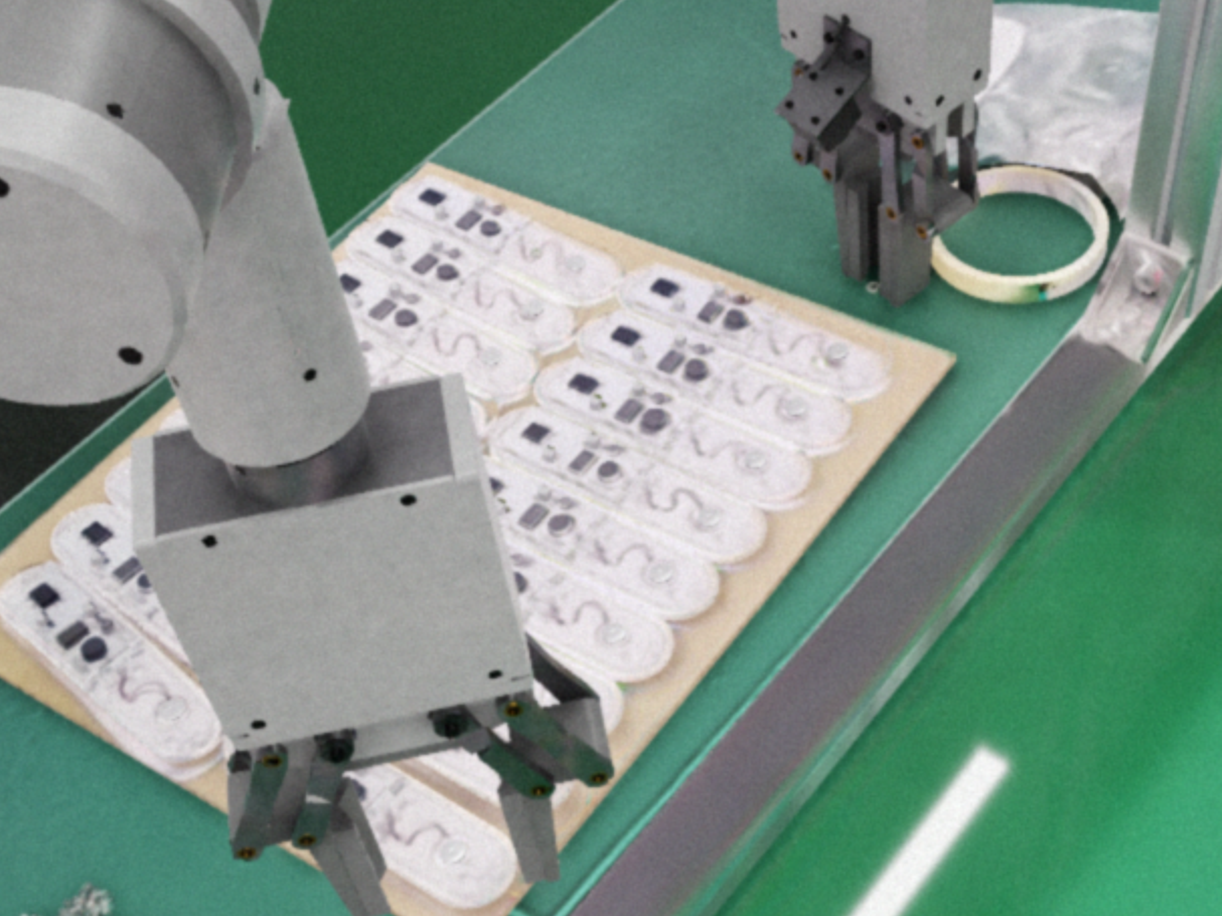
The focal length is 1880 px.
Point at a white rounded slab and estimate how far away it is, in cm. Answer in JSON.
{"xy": [101, 663], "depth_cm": 79.9}
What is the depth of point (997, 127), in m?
0.95
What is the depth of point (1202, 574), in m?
0.82
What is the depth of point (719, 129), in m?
1.01
